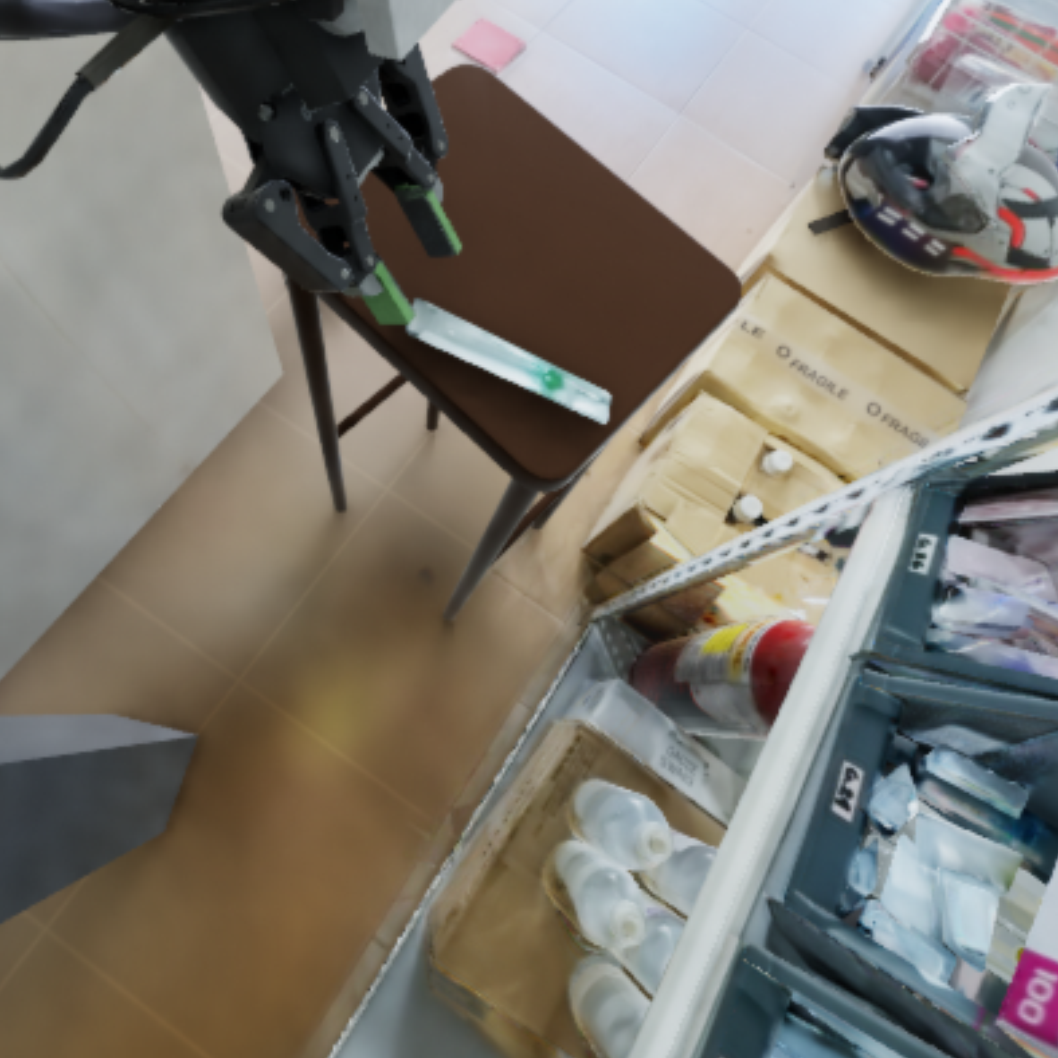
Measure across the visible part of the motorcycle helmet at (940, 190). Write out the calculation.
True size ≈ 26.2 cm
Edges: (930, 113), (952, 276)
Size in pixels = sqrt((952 - 930)^2 + (276 - 113)^2) = 164 px
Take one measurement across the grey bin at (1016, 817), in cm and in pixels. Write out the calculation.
True size ≈ 13.3 cm
Edges: (922, 1003), (974, 689)
Size in pixels = sqrt((974 - 922)^2 + (1003 - 689)^2) = 318 px
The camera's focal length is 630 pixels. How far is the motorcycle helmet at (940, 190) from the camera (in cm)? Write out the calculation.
Distance = focal length * true size / size in pixels = 630 * 26.2 / 164 = 100.6 cm
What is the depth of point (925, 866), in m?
0.28
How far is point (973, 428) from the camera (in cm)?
38.1
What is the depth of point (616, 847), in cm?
65.0
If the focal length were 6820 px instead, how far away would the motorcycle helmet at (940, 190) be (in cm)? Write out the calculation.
Distance = focal length * true size / size in pixels = 6820 * 26.2 / 164 = 1089.5 cm
